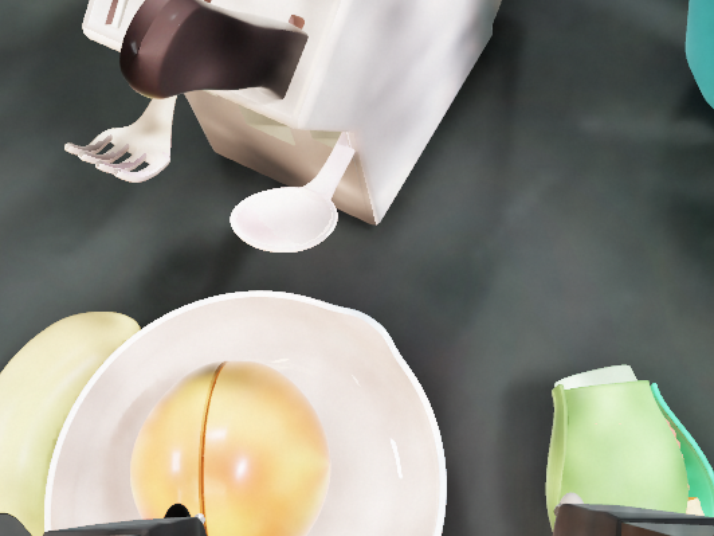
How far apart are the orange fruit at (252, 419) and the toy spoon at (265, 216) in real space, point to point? The toy spoon at (265, 216) lies at a distance from the orange fruit at (252, 419) of about 53 mm.
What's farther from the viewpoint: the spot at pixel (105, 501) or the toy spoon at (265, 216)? When the spot at pixel (105, 501) and the toy spoon at (265, 216) are compared by camera distance, the farther is the spot at pixel (105, 501).
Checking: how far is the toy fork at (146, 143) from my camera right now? The scene depth at the toy fork at (146, 143) is 263 mm.
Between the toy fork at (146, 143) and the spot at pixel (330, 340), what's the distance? The real-world distance between the toy fork at (146, 143) and the spot at pixel (330, 340) is approximately 85 mm.
